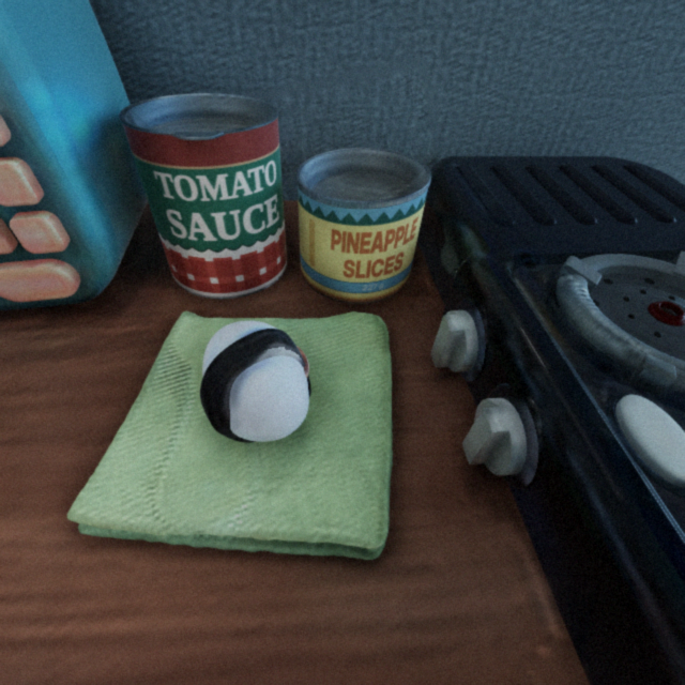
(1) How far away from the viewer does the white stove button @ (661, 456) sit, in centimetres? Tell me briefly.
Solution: Somewhere near 11.2cm.
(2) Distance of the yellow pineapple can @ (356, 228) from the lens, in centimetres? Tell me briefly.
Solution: 18.3cm from the camera.
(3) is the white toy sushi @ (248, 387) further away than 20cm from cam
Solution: no
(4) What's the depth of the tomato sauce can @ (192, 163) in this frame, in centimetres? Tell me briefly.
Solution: Somewhere near 16.1cm.
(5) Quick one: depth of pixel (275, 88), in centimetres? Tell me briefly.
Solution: 24.8cm from the camera.
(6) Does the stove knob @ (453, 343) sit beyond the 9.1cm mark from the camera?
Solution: yes
